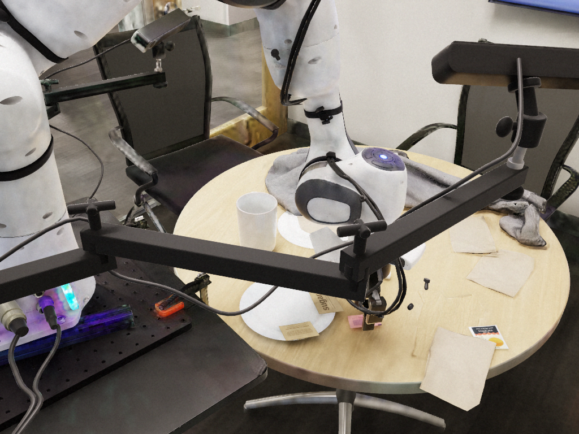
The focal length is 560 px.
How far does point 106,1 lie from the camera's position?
0.621 meters

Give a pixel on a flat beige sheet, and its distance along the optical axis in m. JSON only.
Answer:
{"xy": [461, 365], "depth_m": 0.990}

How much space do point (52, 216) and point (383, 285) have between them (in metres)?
0.686

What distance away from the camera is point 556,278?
120.0 cm

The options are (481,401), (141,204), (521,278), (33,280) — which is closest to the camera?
(33,280)

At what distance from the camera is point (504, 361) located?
1.003m

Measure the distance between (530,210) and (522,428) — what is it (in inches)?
31.85

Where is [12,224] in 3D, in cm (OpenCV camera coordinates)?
(-34.9, 0.9, 70.0)

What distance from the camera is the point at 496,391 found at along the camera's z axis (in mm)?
1844

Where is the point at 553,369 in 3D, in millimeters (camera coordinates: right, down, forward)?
(916, 528, 1929)

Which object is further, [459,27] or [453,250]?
[459,27]

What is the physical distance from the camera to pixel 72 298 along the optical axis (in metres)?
0.780

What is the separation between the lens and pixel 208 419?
1.731m

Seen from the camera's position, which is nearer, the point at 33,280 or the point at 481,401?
the point at 33,280

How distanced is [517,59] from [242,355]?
0.525 metres

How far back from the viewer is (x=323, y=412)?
69.33 inches

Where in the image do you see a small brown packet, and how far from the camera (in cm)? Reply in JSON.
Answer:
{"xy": [303, 330], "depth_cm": 103.7}

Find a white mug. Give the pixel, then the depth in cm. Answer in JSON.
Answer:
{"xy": [250, 226], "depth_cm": 118.5}

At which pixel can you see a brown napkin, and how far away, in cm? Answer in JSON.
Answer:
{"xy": [508, 264], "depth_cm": 123.4}

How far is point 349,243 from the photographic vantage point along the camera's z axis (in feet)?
1.935

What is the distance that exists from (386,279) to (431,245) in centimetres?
17.4
